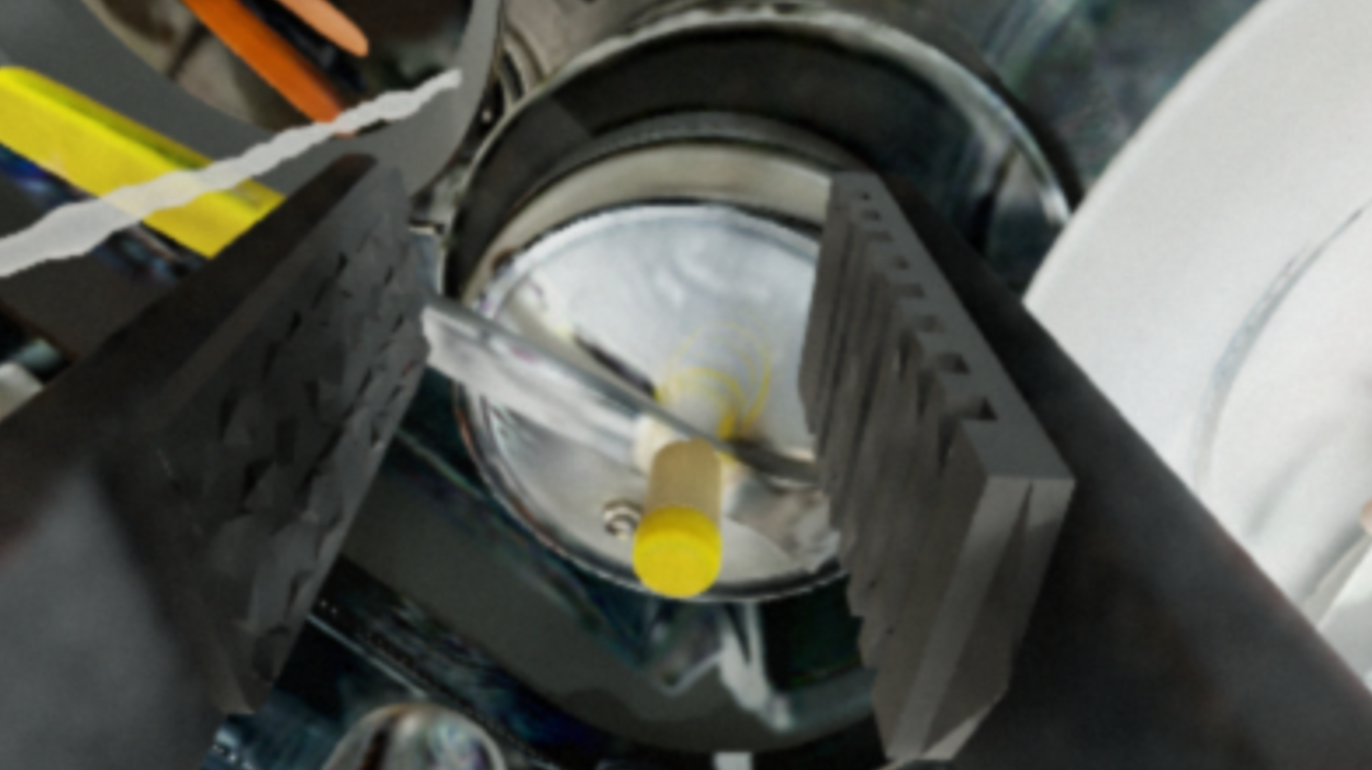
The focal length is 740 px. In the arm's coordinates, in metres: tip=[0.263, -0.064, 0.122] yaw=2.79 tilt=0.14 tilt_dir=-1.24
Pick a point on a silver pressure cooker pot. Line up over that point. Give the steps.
Silver pressure cooker pot: at (743, 166)
Where the gripper would land: (703, 59)
Gap right in the image ≈ 0.014 m
Gap up in the image ≈ -0.023 m
Image right, in the arm's axes = (cos(yaw), sin(yaw)) = (cos(2.79), sin(2.79)) = (-0.939, 0.344)
Image up, in the arm's axes = (-sin(yaw), cos(yaw)) = (-0.344, -0.939)
Move = gap right × image right + gap up × image up = 0.014 × (-0.939, 0.344) + (-0.023) × (-0.344, -0.939) = (-0.005, 0.026) m
Target = tip + move = (0.263, -0.064) + (-0.005, 0.026) = (0.258, -0.038) m
Distance to move = √((-0.005)² + 0.026²) = 0.026 m
Lined up before the move (within 0.02 m)? 0.026 ≥ 0.02, so no
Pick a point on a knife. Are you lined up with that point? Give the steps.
Knife: at (313, 1)
Where the gripper would land: (703, 59)
Gap right in the image ≈ -0.152 m
Gap up in the image ≈ 0.010 m
Image right, in the arm's axes = (cos(yaw), sin(yaw)) = (cos(2.79), sin(2.79)) = (-0.939, 0.344)
Image up, in the arm's axes = (-sin(yaw), cos(yaw)) = (-0.344, -0.939)
Move = gap right × image right + gap up × image up = -0.152 × (-0.939, 0.344) + 0.010 × (-0.344, -0.939) = (0.139, -0.062) m
Target = tip + move = (0.263, -0.064) + (0.139, -0.062) = (0.402, -0.126) m
Distance to move = √(0.139² + (-0.062)²) = 0.152 m
Lined up (within 0.02 m)? 0.152 ≥ 0.02, so no
